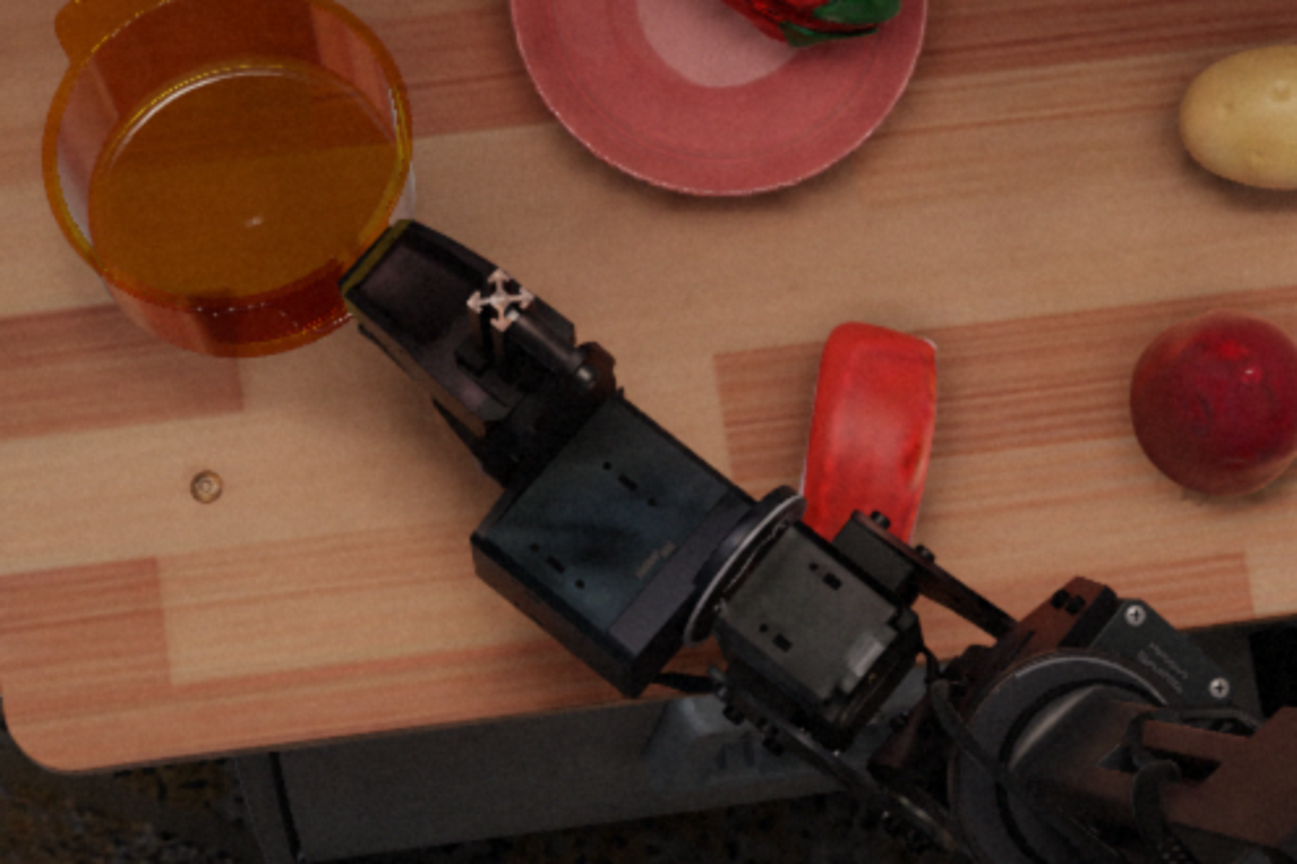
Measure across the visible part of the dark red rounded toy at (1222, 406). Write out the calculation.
Real span ≈ 4.5 cm
Opposite edges: (1222, 308), (1222, 495)
Span in the image = 495 - 308 = 187 px
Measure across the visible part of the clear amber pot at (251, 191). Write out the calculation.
Real span ≈ 8.3 cm
Opposite edges: (41, 142), (414, 183)
Span in the image = √((414 - 41)² + (183 - 142)²) = 375 px
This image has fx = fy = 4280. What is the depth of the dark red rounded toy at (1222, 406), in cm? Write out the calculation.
Distance = focal length · real span / span in the image = 4280 · 4.5 / 187 = 103.0 cm
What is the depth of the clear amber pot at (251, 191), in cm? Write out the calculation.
Distance = focal length · real span / span in the image = 4280 · 8.3 / 375 = 94.7 cm
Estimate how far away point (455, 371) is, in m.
0.902
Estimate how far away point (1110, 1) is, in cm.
101.4
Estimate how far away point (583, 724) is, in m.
1.135
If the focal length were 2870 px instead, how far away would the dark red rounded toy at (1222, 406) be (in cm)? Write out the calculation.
Distance = focal length · real span / span in the image = 2870 · 4.5 / 187 = 69.1 cm
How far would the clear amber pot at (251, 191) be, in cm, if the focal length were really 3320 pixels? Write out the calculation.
Distance = focal length · real span / span in the image = 3320 · 8.3 / 375 = 73.5 cm
